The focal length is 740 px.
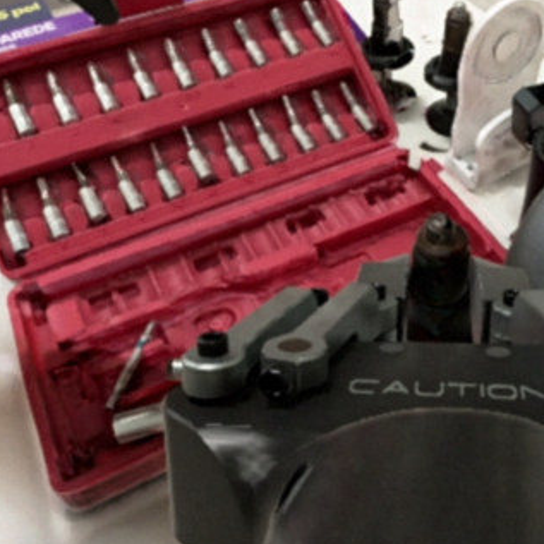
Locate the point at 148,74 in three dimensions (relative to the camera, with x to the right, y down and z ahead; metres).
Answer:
(-0.072, -0.119, 0.455)

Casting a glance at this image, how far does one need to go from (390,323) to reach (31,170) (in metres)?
0.312

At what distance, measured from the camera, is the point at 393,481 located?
79mm

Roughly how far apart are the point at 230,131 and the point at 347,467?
0.382 meters

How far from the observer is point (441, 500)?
74 millimetres

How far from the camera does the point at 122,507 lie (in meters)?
0.336

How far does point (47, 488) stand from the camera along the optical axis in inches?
13.68

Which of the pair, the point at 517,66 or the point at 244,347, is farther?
the point at 517,66

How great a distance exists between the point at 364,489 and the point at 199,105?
38.6 centimetres

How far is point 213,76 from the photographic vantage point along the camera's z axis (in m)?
0.449

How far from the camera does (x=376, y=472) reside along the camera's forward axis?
0.269 feet

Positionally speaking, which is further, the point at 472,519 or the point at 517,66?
the point at 517,66

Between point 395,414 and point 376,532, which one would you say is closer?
point 376,532

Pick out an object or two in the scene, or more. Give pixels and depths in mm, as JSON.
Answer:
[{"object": "white bracket", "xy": [489, 143], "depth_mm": 423}]

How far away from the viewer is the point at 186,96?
0.443m

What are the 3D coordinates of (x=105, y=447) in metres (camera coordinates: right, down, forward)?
(-0.071, 0.076, 0.350)

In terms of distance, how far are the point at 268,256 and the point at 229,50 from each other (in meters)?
0.147

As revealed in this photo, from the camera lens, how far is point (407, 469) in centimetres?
8.0
